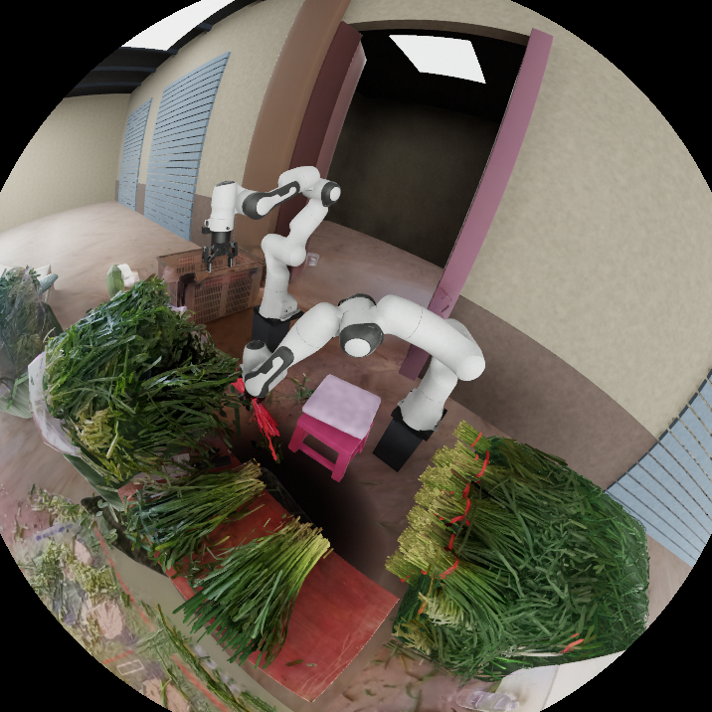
Between point (516,322) and point (328,415), the object deeper in the scene is point (516,322).
Between point (528,432) and point (440,398), the object deeper in the scene is point (528,432).
Between the pale seat seen at (340,403) and point (467,618), the object deeper in the scene is the pale seat seen at (340,403).
Between point (560,371) and point (615,249), the object deeper in the scene is point (560,371).
Point (440,398) and the pale seat seen at (340,403) sit about 361 millimetres from each other.
In the real scene, point (467,618) and point (615,249) are separated by 1577 millimetres, point to point.
